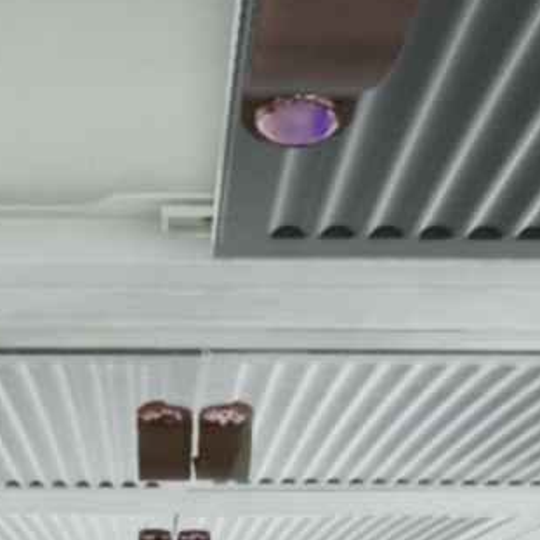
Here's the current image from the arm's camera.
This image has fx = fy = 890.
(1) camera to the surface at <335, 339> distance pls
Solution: 26.6 centimeters
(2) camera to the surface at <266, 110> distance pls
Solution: 15.1 centimeters
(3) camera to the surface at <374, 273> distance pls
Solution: 22.4 centimeters
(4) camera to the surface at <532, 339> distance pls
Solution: 27.2 centimeters
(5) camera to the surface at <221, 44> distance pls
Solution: 29.0 centimeters
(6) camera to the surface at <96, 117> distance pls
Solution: 27.2 centimeters
